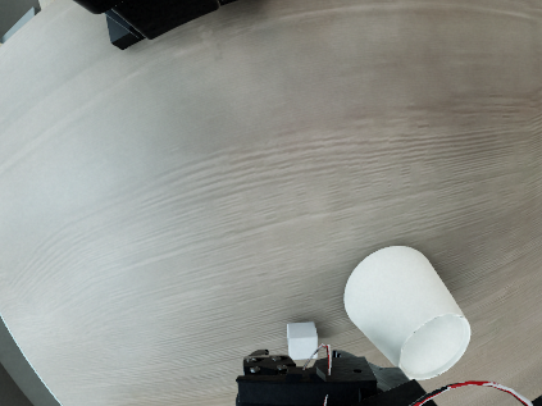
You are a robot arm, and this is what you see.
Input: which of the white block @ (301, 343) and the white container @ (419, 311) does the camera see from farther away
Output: The farther one is the white block.
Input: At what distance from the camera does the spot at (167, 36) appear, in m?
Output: The camera is 0.163 metres from the spot at (167, 36).
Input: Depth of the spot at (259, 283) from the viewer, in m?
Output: The depth is 0.192 metres.
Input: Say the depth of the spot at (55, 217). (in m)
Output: 0.184 metres from the camera.
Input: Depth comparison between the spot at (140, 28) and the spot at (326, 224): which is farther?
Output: The spot at (326, 224) is further.
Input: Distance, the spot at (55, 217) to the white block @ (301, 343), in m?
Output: About 0.205 metres, straight-line.
